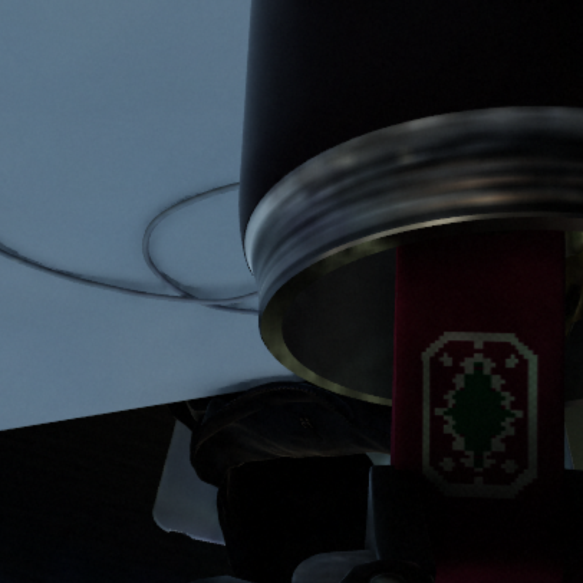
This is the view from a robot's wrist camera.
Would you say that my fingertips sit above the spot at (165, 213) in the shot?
No

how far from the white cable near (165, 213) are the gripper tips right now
About 40.6 cm

